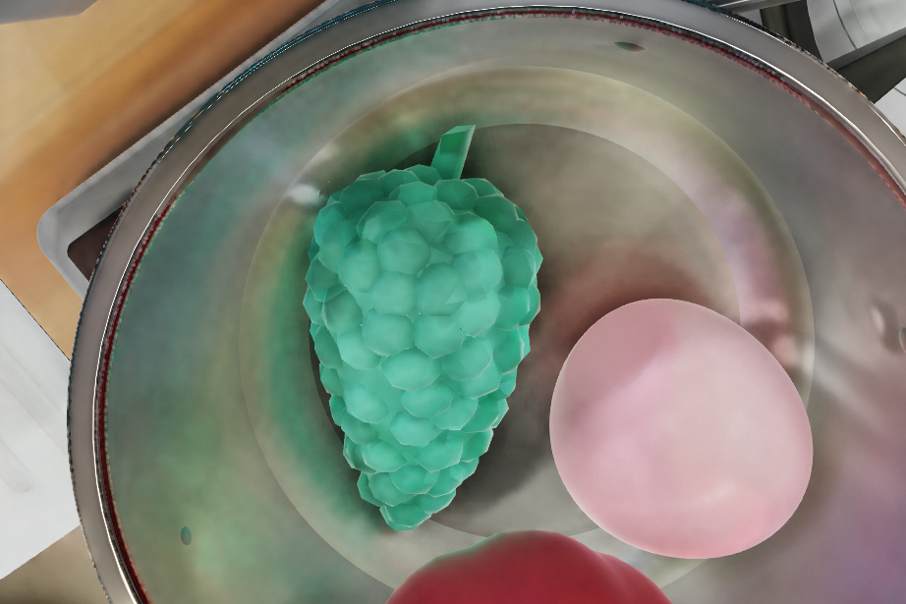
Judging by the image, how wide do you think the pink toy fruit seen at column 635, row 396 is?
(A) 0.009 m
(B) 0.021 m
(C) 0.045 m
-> C
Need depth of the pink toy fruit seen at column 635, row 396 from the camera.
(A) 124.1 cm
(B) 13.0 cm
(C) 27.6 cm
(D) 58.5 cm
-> B
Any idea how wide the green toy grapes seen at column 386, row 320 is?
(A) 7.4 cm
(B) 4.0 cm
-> B
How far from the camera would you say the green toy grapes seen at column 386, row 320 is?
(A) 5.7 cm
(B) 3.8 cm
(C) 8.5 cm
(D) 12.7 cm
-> D
